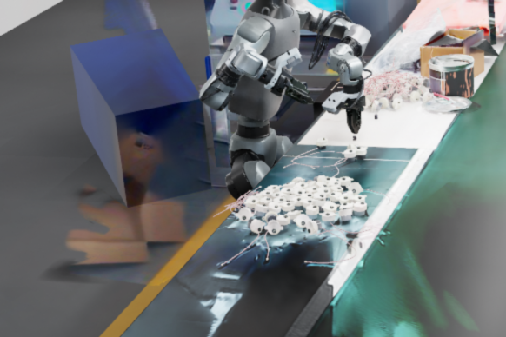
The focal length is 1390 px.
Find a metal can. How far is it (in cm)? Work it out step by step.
Position in the image: (447, 69)
Edge pixels: (429, 75), (473, 75)
Size in pixels = 473 - 429 = 44 px
True size ≈ 12.8 cm
Distance = focal length * true size / size in pixels = 1390 * 12.8 / 44 = 404.4 cm
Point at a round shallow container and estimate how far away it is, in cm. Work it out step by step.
Position in the image: (439, 103)
Edge pixels: (422, 107), (471, 102)
Size in pixels = sqrt((471 - 422)^2 + (107 - 102)^2) = 49 px
True size ≈ 14.3 cm
Distance = focal length * true size / size in pixels = 1390 * 14.3 / 49 = 405.7 cm
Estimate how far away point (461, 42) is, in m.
4.22
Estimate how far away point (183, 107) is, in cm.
538.5
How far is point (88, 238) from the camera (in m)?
5.17
